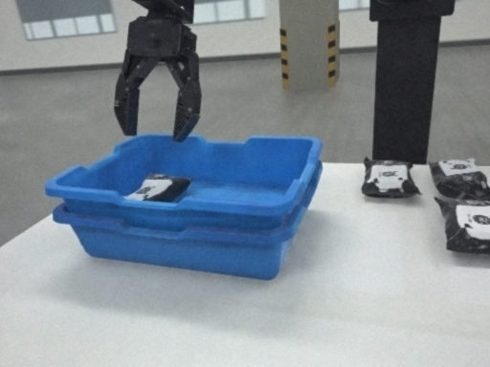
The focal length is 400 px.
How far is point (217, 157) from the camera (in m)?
0.642
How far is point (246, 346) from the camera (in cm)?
37.6
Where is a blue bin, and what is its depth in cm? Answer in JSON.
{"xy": [189, 244], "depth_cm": 45.8}
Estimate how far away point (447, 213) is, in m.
0.520
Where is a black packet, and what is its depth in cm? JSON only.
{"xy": [374, 183], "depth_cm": 63.2}
